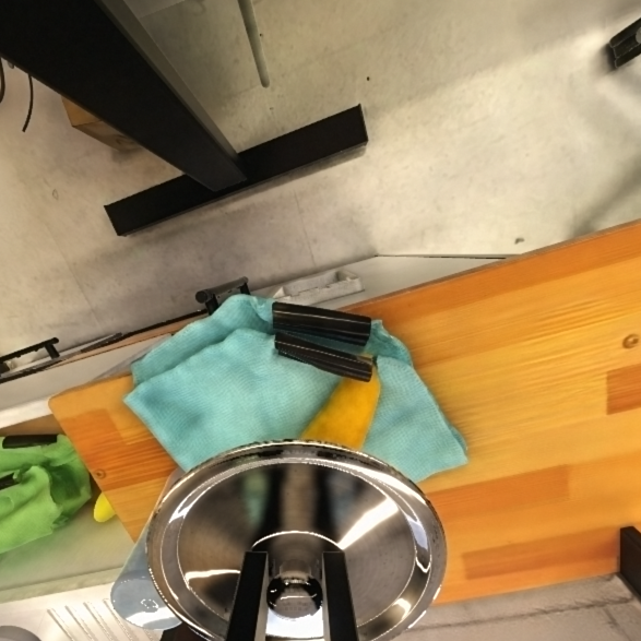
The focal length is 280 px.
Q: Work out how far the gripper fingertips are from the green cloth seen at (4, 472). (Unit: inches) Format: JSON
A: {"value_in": 14.8}
